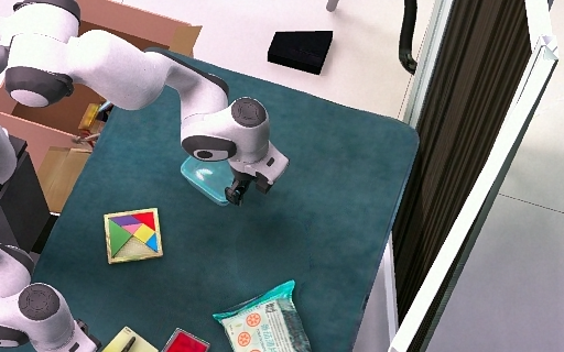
Prompt: what is distance of the point at column 299, row 158 to the camera
Give it in centimeters.
Response: 249 cm

Prompt: At what distance from the camera does the wooden tangram puzzle at column 140, row 251 appear? Give it in centimeters.
Response: 236 cm

Prompt: How far back from the lens is the point at column 461, row 70? Give it in centimeters.
Response: 207 cm

Prompt: What is the distance between the point at column 274, row 307 and the wooden tangram puzzle at column 140, row 251, measured point to point? Give it in centimeters.
Response: 33 cm

